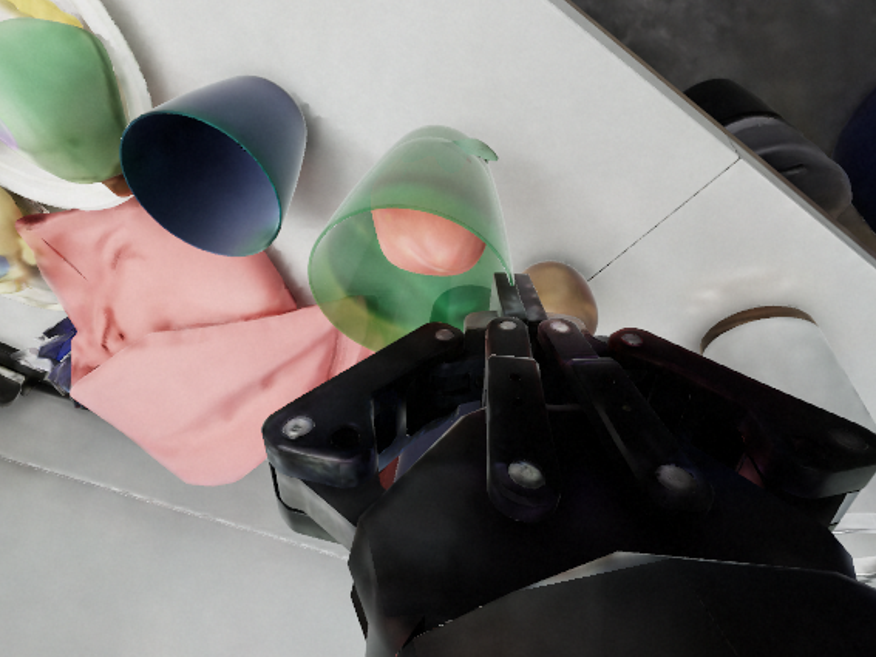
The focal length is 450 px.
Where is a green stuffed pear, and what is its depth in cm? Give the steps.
Pixel: (74, 90)
Edge pixels: (14, 151), (98, 40)
Apparent size = √((98 - 14)² + (151 - 40)²) = 139 px
Real size ≈ 7.0 cm
Depth = focal length × real size / apparent size = 450 × 7.0 / 139 = 22.7 cm
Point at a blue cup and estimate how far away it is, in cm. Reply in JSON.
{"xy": [212, 189], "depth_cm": 26.7}
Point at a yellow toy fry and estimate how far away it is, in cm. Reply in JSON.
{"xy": [27, 2], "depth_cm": 23.4}
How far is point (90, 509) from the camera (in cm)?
54.1
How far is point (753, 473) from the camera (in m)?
0.096
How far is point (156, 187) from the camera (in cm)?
24.0
